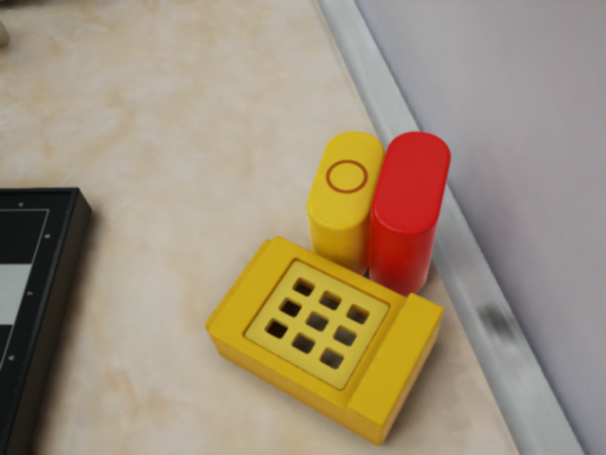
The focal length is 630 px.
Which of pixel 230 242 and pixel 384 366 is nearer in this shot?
pixel 384 366

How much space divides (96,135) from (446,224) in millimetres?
238

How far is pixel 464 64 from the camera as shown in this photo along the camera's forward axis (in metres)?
0.341

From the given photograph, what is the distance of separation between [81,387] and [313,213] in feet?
0.499

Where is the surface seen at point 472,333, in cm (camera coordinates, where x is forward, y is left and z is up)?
(34.5, -9.3, -5.8)

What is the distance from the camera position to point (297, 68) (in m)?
0.445

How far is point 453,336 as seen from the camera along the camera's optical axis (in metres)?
0.329

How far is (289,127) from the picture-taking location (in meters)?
0.415

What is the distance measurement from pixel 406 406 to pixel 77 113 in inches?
11.60

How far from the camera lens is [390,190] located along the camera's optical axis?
0.301 m

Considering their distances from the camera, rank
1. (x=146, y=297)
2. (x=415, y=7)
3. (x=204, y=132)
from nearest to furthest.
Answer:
(x=146, y=297) → (x=415, y=7) → (x=204, y=132)

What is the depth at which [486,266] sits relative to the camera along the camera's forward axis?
36.7cm

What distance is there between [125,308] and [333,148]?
14.6 cm

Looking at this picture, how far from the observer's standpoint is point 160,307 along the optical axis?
35.0 centimetres

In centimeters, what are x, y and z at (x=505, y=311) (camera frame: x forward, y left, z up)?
(35.1, -11.3, -4.7)

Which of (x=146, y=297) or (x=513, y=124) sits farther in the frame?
(x=146, y=297)

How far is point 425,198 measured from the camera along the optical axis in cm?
29.7

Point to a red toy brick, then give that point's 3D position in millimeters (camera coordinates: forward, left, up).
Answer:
[395,235], at (291, -43, -4)
